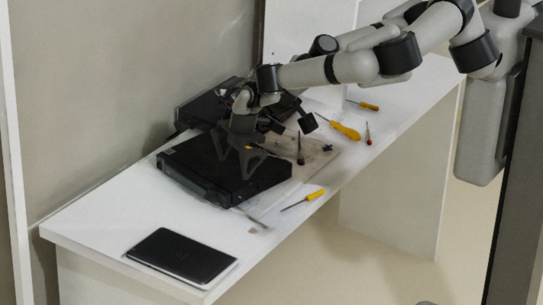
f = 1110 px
[INFO] dist the black tablet at x=188, y=255 to the flat black box at x=199, y=181: 0.25 meters
[INFO] the surface at x=412, y=133 to the large yellow screwdriver at x=352, y=133 dist: 0.67 meters
[INFO] proximity winner the large yellow screwdriver at x=352, y=133 vs the surface at x=179, y=234: the surface at x=179, y=234
[INFO] distance from camera to the black tablet at x=188, y=255: 2.44 meters
